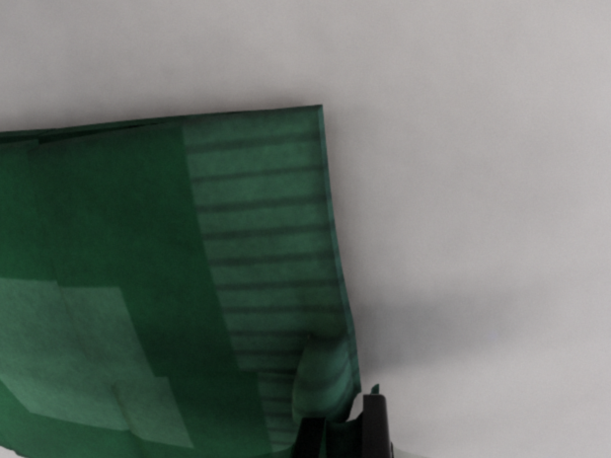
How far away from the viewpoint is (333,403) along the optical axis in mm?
93

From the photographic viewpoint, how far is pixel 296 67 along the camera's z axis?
9.1 centimetres

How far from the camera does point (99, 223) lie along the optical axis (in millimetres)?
94

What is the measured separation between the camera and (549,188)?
0.349ft

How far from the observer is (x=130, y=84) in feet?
0.296

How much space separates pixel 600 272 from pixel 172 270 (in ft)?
0.495

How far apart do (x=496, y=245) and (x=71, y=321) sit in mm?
136

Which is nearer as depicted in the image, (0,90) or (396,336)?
(0,90)

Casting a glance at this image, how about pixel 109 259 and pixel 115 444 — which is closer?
pixel 109 259

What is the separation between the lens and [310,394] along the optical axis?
9.2 cm

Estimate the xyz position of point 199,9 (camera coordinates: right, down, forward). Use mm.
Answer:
(-28, -53, 84)

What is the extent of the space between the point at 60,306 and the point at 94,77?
2.68 inches

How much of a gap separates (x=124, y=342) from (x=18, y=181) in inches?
2.17

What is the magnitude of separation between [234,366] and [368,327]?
0.144 ft

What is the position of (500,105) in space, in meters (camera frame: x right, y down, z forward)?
(0.054, -0.034, 0.095)

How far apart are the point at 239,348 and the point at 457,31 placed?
0.105 m

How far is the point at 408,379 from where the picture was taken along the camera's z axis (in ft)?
0.440

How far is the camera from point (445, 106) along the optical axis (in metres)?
0.095

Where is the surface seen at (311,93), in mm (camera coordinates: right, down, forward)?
(1, -34, 93)

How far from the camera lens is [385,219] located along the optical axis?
0.108 metres
